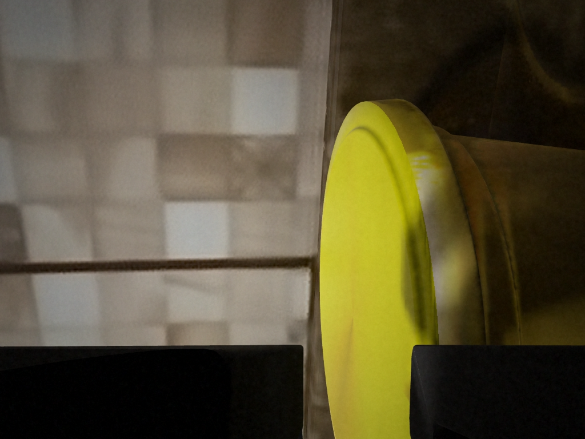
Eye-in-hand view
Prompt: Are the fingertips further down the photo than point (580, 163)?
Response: yes

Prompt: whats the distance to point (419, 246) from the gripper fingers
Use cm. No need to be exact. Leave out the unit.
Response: 3

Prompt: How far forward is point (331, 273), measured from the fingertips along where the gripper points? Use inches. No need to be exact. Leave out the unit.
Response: 4

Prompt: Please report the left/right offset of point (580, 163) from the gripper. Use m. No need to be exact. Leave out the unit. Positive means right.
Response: 0.06

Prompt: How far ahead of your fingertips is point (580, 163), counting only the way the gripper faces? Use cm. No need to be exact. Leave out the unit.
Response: 6

